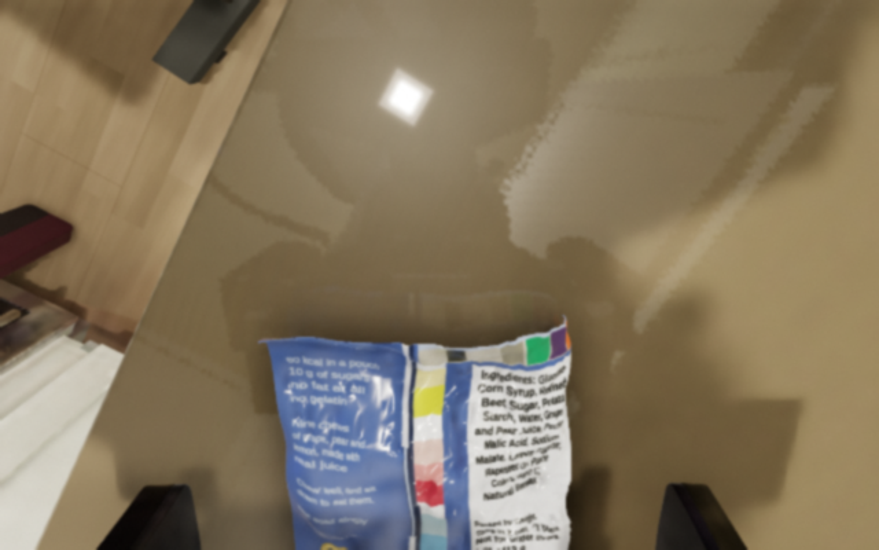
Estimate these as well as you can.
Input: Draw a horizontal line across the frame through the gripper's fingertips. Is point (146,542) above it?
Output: No.
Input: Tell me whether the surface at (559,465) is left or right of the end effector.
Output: Relative to the gripper, the surface at (559,465) is on the right.
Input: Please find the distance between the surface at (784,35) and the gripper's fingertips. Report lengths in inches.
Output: Measured from the fingertips, the surface at (784,35) is 4.2 inches away.
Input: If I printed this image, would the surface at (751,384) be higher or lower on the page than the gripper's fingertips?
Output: In the image, the surface at (751,384) appears higher than the gripper's fingertips.
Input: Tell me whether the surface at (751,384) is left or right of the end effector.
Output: Measured against the claw, the surface at (751,384) lies right.
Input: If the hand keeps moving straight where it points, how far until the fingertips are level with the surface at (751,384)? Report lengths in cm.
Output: The remaining forward travel before the fingers are even with the surface at (751,384) is 1.3 centimetres.
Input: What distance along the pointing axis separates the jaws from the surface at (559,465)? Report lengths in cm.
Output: Measured along the approach axis, the fingertips are short of the surface at (559,465) by 0.7 centimetres.
